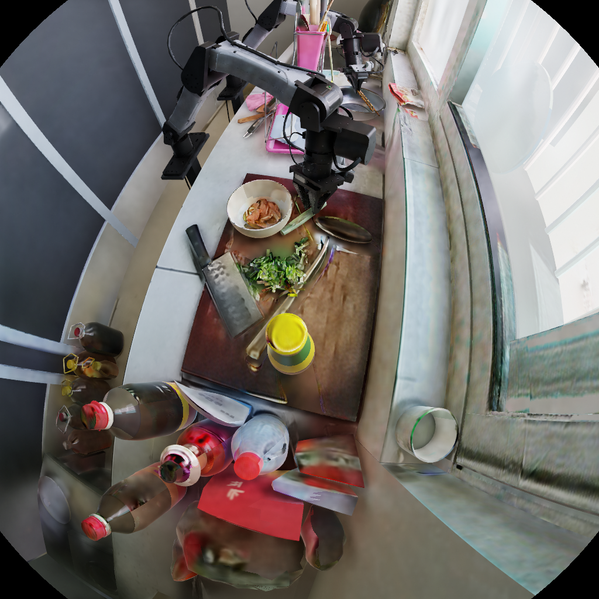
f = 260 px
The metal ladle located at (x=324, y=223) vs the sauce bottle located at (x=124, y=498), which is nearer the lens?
the sauce bottle
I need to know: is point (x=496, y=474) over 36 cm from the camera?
no
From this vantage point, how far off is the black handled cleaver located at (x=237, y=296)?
52.9 cm
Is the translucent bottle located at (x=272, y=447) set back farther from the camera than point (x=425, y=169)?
no
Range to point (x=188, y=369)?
48.5 cm
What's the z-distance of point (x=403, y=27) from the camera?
61.2 cm
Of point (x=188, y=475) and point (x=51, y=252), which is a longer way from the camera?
point (x=51, y=252)
